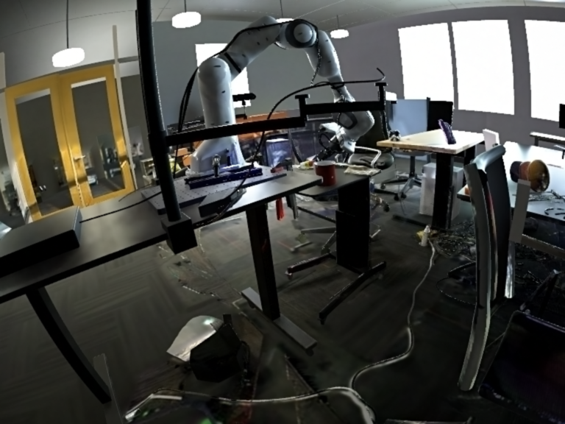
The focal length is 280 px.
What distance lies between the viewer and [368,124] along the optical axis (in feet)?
3.563

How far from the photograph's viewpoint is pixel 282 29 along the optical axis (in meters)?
0.849

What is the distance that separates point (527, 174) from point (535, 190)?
0.113m

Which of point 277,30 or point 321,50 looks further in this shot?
point 321,50

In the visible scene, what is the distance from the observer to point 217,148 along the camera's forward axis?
906 millimetres

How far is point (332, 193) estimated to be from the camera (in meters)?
1.790

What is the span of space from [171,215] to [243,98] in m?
1.071

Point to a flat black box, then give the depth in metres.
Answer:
[59, 229], 0.569 metres

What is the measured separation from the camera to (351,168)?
1387 millimetres

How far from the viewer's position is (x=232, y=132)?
568mm

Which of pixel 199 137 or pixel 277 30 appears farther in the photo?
pixel 277 30

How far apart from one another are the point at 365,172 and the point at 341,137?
0.250m

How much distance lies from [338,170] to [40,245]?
1.322 m

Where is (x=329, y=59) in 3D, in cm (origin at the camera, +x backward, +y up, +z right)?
(-93.2, 57.1, 17.5)

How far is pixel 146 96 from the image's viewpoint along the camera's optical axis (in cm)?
50.6

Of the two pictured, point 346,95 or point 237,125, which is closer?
point 237,125

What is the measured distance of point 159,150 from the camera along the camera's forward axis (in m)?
0.545

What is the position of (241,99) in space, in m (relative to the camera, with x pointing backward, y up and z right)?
(-1.461, 0.623, -0.227)
